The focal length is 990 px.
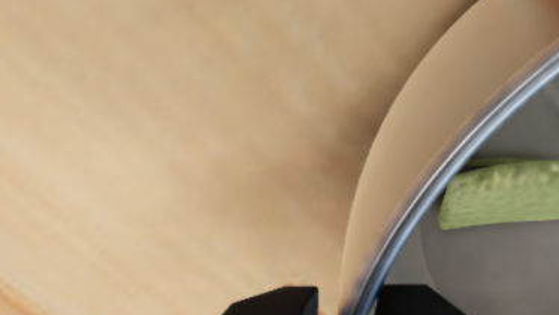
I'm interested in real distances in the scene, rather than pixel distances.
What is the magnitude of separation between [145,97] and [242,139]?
0.63 inches

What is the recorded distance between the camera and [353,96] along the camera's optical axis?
15.1 centimetres

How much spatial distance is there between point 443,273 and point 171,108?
0.053 metres

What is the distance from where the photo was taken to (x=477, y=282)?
164mm

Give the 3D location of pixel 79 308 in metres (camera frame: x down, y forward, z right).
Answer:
(0.025, 0.164, -0.033)

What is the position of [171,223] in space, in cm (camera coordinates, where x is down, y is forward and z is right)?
(1.0, 15.8, -1.7)

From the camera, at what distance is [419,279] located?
16.2cm

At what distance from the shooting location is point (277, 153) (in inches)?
6.08

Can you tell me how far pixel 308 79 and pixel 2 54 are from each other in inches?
1.71

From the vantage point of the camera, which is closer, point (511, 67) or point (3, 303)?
point (511, 67)

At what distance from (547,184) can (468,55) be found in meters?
0.050

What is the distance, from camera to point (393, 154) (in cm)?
11.6

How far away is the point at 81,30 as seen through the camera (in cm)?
14.1

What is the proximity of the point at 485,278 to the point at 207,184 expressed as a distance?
4.9 centimetres

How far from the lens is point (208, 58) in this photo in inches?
5.72

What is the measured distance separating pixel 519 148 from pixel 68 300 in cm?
7.7

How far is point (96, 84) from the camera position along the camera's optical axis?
0.145 meters

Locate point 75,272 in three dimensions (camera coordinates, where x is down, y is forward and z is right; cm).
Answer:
(1.9, 16.1, -3.3)

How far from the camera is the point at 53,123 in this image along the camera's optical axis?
0.147 meters
